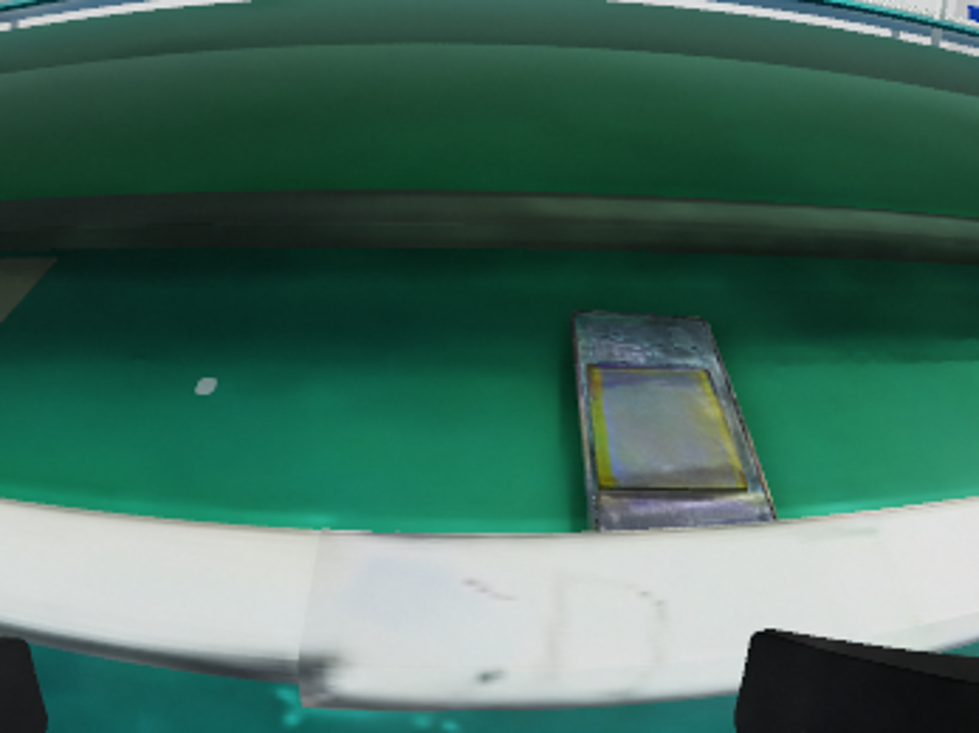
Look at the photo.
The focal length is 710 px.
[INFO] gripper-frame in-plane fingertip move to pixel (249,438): 0.078 metres left, then 0.034 metres down
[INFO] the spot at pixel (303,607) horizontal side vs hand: left
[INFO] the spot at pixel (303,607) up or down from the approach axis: down
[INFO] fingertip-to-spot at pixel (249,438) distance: 0.258 metres
